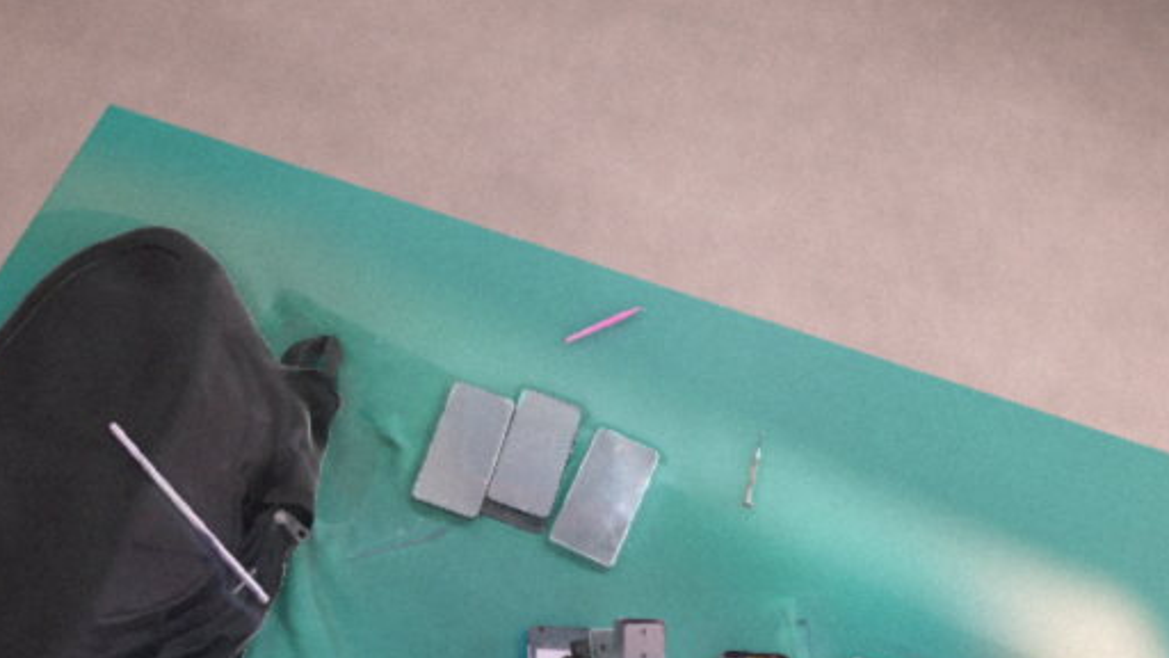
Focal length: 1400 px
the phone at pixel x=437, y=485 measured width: 0.08 m.
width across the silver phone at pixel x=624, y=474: 0.07 m.
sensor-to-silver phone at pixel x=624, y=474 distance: 1.58 m.
